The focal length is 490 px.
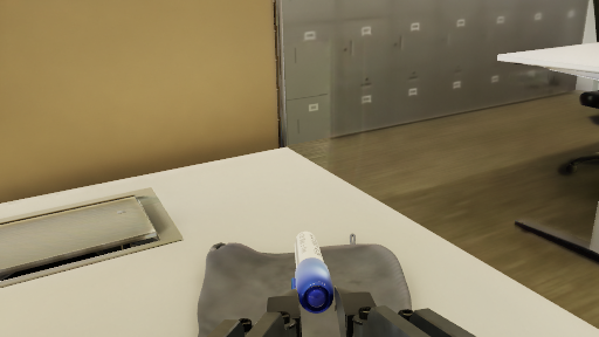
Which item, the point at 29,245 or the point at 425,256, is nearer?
the point at 425,256

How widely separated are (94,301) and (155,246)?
7.9 centimetres

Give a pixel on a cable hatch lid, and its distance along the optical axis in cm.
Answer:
(67, 233), 44.5 cm

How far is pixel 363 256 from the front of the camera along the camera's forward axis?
0.37 meters

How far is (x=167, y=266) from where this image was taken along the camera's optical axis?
0.39m

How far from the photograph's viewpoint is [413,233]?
428 mm

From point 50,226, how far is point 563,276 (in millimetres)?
1778

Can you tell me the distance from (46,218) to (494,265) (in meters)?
1.71

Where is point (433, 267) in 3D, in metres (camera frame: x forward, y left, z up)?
(0.376, -0.104, -0.076)

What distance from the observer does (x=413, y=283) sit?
35.6 cm

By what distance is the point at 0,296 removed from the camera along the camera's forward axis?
0.36 metres

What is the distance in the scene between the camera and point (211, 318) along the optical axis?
1.030ft

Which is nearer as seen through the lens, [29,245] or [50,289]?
[50,289]

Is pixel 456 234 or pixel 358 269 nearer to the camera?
pixel 358 269

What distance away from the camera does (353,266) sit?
36.6 cm

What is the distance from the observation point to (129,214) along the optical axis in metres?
0.48

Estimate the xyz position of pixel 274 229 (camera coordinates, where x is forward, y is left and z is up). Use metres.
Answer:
(0.444, 0.023, -0.056)

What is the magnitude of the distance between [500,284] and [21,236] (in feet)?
1.34
